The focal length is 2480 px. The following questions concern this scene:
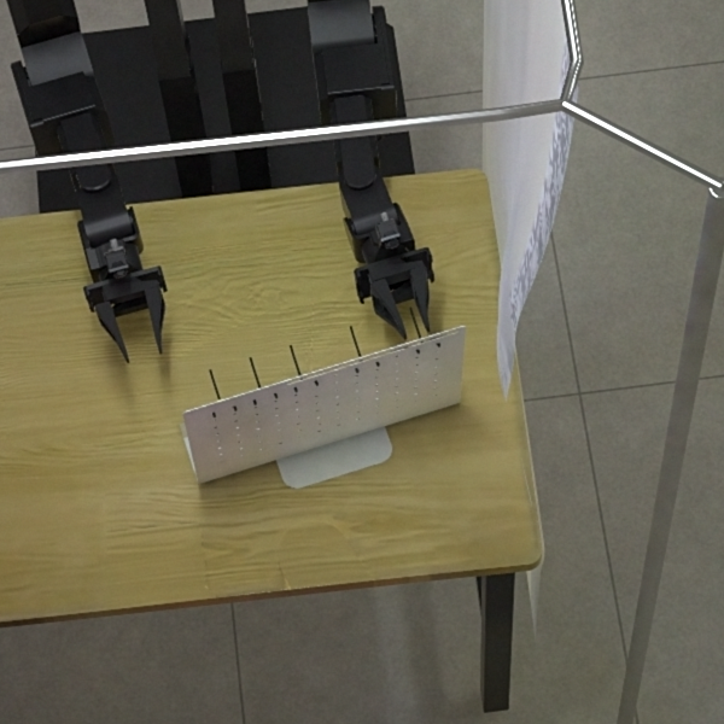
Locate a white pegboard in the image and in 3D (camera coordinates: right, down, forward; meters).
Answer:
(432, 389), at (0.090, 0.035, 3.156)

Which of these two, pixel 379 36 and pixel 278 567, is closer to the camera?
pixel 278 567

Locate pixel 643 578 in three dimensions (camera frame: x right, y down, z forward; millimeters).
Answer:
(330, 254, 2907)

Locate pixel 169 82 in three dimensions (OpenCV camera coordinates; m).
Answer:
(-0.284, -0.413, 3.657)

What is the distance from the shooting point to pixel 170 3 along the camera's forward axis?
348.1 centimetres

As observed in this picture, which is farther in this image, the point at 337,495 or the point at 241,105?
the point at 241,105

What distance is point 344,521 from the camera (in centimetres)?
317.0

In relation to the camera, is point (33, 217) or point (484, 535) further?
point (33, 217)

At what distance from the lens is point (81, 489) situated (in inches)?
126.16

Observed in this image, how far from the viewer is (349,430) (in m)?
3.197

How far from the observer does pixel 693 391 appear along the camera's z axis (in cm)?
243.7

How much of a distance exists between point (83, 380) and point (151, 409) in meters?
0.101

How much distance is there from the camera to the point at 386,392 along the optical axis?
10.215ft

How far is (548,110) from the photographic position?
2134mm

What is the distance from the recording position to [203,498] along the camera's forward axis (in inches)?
125.66

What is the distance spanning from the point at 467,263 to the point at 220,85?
88.1cm

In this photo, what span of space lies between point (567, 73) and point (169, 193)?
6.181 ft

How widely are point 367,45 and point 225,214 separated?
300 millimetres
